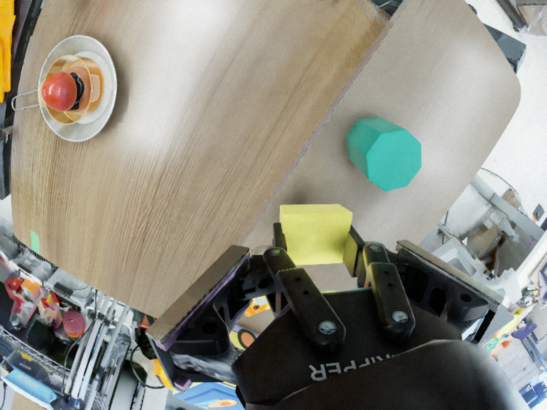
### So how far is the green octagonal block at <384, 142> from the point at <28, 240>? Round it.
62 cm

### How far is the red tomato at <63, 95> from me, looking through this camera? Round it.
20 cm

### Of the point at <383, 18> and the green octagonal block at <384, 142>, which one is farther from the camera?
The point at <383, 18>

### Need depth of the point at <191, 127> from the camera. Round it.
29 cm

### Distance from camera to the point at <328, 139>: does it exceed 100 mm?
Yes

